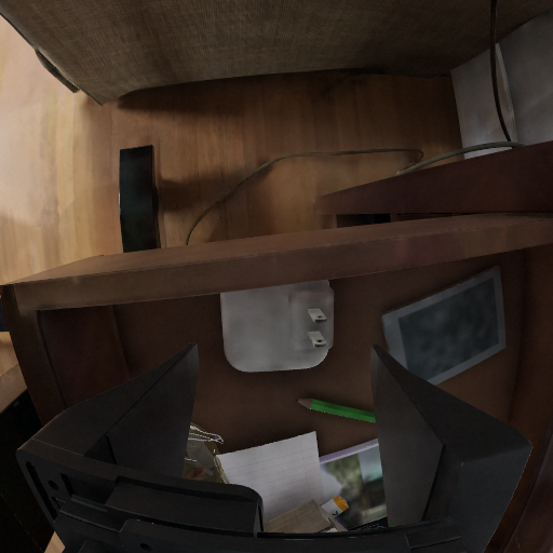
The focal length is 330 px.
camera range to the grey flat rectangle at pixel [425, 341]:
8.2 inches.
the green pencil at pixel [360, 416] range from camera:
8.3 inches.
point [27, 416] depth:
7.0 inches.
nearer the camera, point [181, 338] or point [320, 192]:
Point [181, 338].
